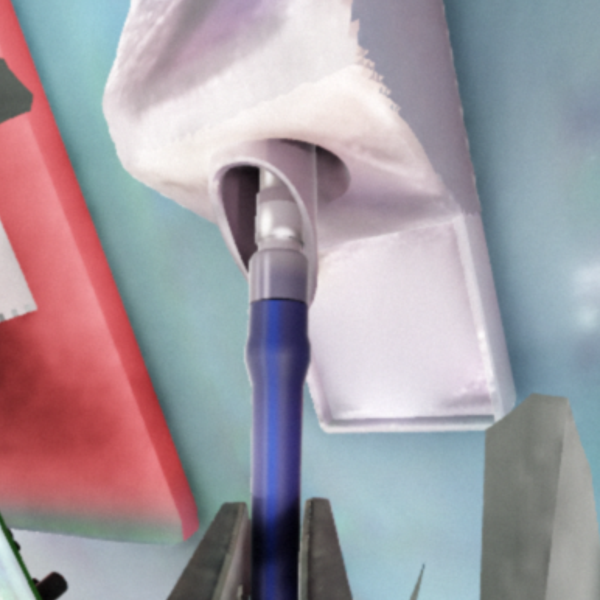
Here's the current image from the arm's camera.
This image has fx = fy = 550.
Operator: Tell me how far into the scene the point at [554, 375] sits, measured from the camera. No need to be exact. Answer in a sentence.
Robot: Relative to the camera, the point at [554, 375] sits at a depth of 16 cm.
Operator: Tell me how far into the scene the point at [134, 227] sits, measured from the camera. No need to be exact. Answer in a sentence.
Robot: Relative to the camera, the point at [134, 227] sits at a depth of 23 cm.
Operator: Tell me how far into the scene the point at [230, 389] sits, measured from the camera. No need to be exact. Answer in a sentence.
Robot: Relative to the camera, the point at [230, 389] sits at a depth of 23 cm.
